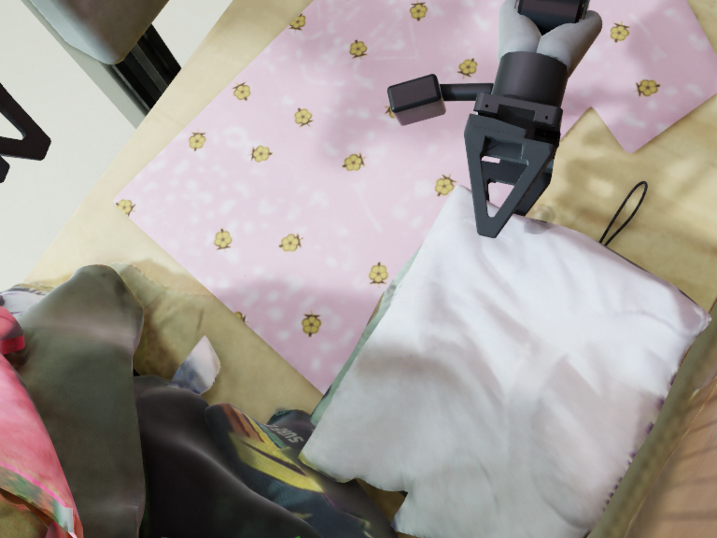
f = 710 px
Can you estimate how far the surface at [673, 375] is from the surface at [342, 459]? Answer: Roughly 266 mm
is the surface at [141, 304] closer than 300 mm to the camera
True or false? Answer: False
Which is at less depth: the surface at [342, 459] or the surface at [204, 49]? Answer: The surface at [342, 459]
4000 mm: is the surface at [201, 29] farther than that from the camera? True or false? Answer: False
